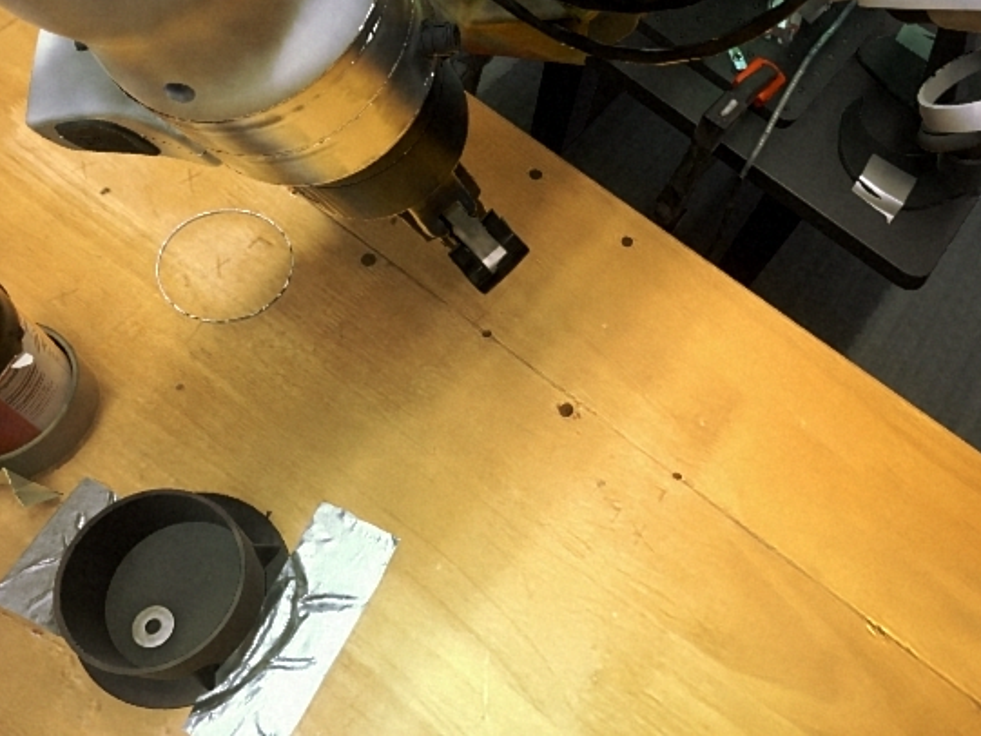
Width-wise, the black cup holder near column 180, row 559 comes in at 9.2 centimetres.
